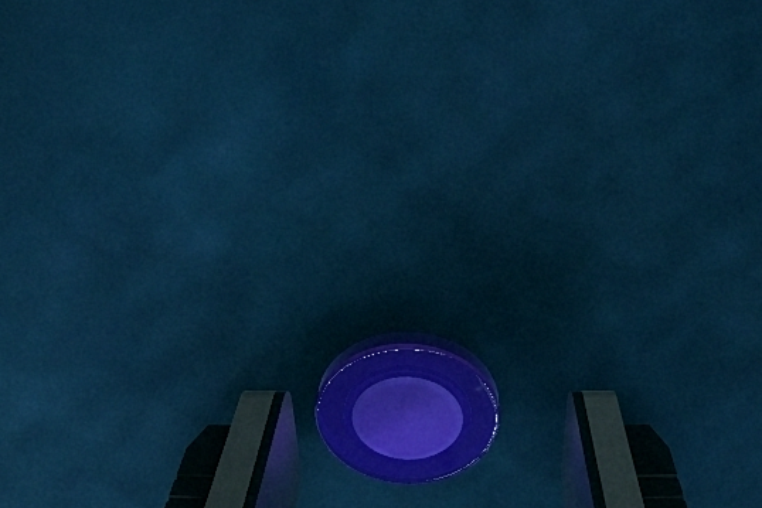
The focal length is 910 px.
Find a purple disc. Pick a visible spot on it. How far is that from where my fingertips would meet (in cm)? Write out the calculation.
Where the fingertips would meet: at (429, 453), depth ≈ 14.2 cm
Purple disc: at (387, 403), depth ≈ 14.4 cm
Forward = object depth - fingertip depth = 14.4 - 14.2 = 0.2 cm
Right of the fingertips ≈ -0.7 cm
Down from the fingertips ≈ -0.8 cm
Straight-line distance = sqrt(forward^2 + right^2 + down^2) = sqrt(0.2^2 + (-0.7)^2 + (-0.8)^2) = 1.1 cm
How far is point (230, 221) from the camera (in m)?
0.13
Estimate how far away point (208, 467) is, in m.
0.13
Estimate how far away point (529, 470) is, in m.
0.16
